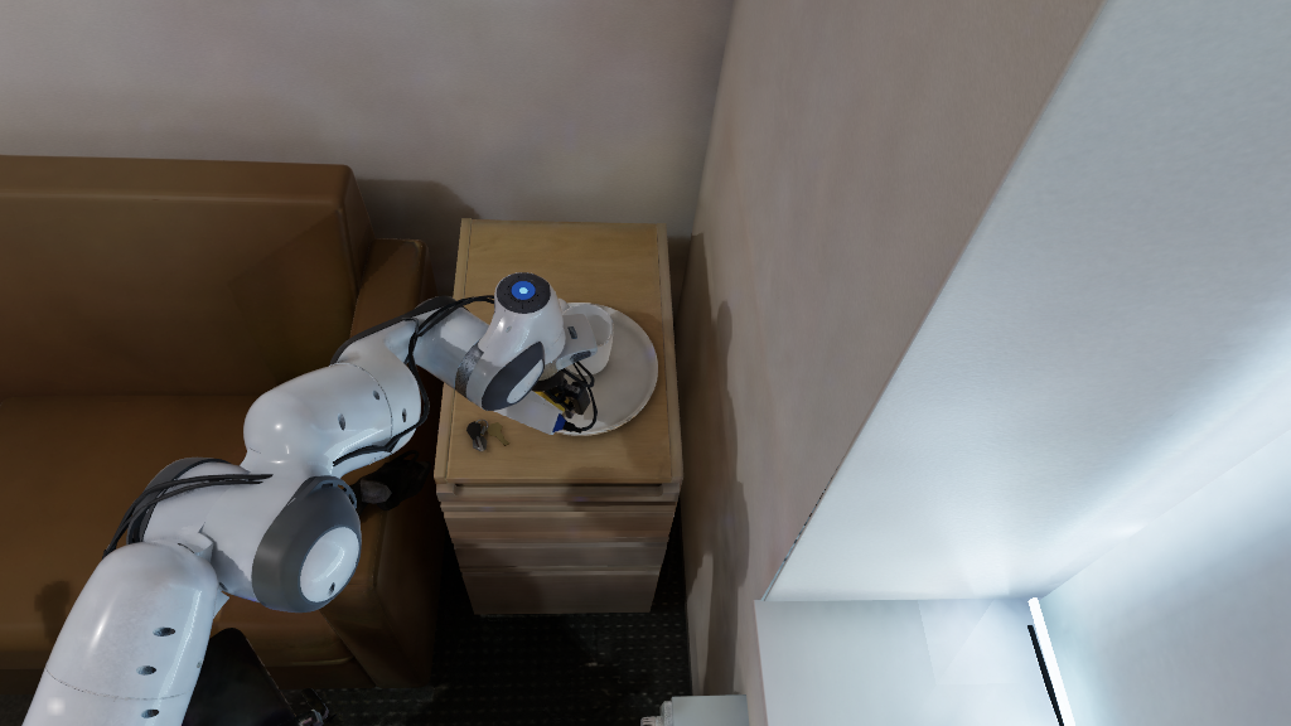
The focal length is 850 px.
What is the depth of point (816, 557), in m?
1.078
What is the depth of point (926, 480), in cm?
90.1
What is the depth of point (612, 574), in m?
1.670
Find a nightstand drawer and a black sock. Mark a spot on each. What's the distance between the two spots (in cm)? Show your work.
Nightstand drawer: pixel (658, 524), depth ≈ 147.2 cm
Black sock: pixel (378, 488), depth ≈ 129.5 cm
Gap across the image ≈ 43.9 cm
Depth gap = 147.2 - 129.5 = 17.7 cm
Distance = sqrt(gap across the image^2 + depth gap^2) = sqrt(43.9^2 + 17.7^2) = 47.3 cm
